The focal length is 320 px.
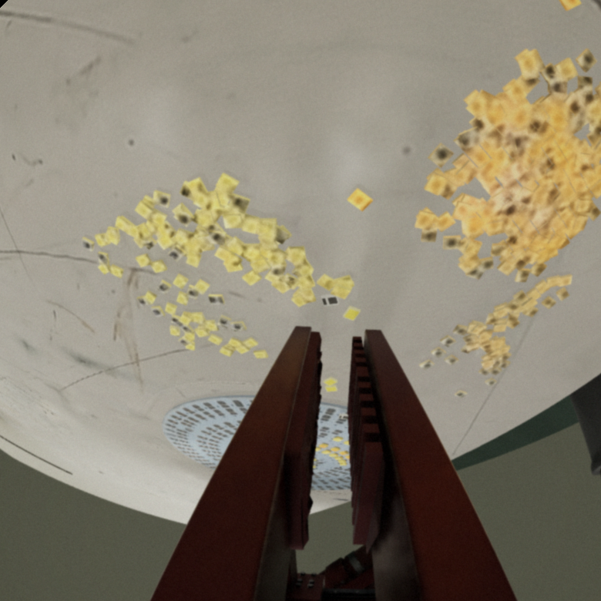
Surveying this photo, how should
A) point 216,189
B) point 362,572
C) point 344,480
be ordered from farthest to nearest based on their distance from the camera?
point 362,572 → point 344,480 → point 216,189

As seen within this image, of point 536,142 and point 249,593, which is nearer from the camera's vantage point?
point 249,593

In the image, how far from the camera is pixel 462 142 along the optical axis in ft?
0.14

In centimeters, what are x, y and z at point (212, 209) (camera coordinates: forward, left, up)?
(6.0, 1.7, 1.8)

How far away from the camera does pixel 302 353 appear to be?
0.198ft

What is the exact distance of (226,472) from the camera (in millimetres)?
29

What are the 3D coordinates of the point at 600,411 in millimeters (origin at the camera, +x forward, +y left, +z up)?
(278, -397, -136)

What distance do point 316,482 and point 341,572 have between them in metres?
0.41

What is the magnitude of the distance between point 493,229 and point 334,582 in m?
0.59

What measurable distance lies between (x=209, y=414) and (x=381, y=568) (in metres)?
0.11

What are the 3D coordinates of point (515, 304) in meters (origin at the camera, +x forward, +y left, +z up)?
(0.066, -0.051, 0.000)

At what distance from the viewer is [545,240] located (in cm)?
5.2

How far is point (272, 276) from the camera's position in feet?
0.23

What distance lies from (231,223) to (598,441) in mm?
496

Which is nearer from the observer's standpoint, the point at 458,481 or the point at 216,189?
the point at 458,481

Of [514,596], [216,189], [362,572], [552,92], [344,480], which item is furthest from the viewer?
[362,572]

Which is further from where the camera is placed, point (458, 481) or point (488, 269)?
point (488, 269)

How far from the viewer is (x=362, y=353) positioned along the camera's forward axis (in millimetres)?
63

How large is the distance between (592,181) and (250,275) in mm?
74

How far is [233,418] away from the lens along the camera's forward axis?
0.12 meters

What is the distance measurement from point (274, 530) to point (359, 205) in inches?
2.00

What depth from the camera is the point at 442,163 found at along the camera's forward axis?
48 mm

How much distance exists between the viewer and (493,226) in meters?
0.05
